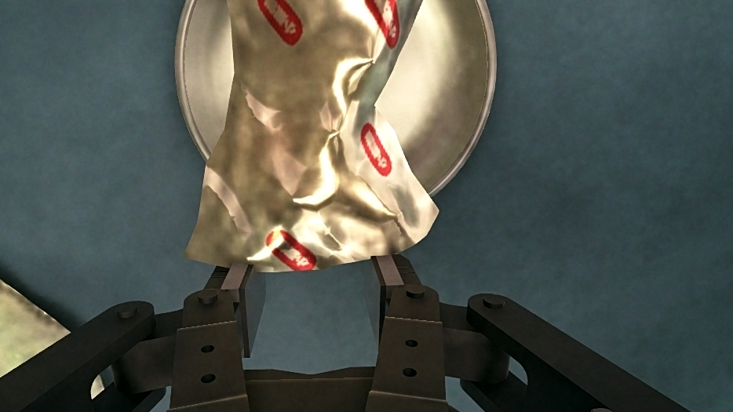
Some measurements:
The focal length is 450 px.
[INFO] left-right and up-down from the tool axis to the spot at pixel [545, 10] (inches): right by 4.1 and up by 3.6
[INFO] approach-axis distance from the jaw tips to the spot at pixel [33, 61] (inches): 3.0
[INFO] lateral correction for the spot at pixel [33, 61] (inches): left by 4.9
[INFO] the spot at pixel [33, 61] up/down offset (gripper frame) (inches): up by 2.8
[INFO] tool tip to the spot at pixel [545, 10] along axis (inches): 3.1
